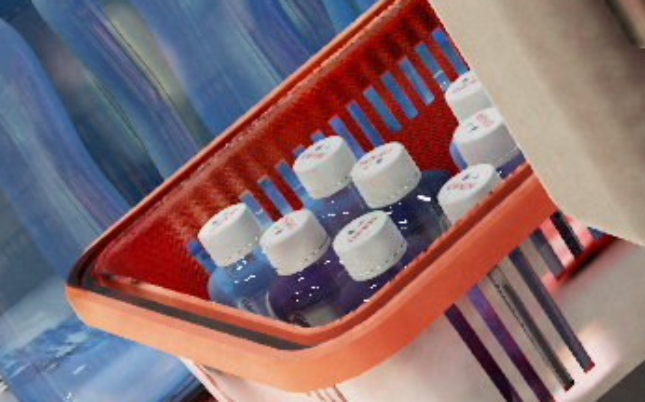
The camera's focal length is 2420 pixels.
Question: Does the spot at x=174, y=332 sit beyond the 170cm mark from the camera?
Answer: No

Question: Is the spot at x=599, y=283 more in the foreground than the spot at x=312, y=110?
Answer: Yes

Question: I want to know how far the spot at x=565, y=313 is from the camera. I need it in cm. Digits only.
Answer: 113.1

